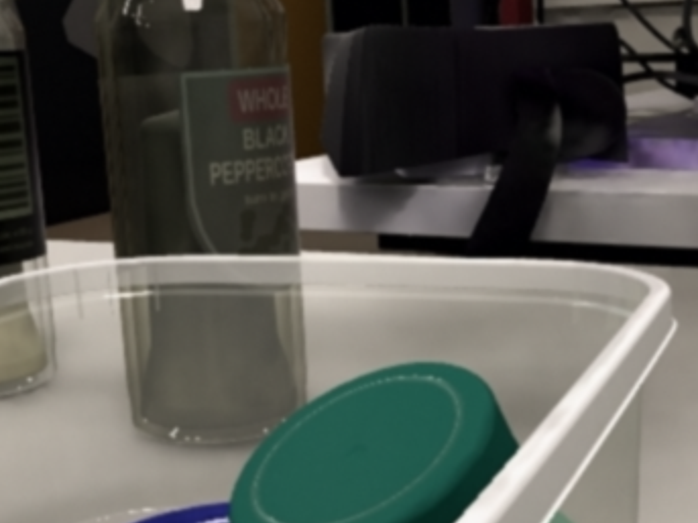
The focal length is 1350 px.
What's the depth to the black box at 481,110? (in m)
0.627 m.
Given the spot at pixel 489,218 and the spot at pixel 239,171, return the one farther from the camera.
The spot at pixel 489,218.
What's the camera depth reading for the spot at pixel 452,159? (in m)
0.631 m.
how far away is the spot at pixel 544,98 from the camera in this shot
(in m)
0.615 m.
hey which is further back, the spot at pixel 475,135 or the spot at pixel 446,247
The spot at pixel 446,247.
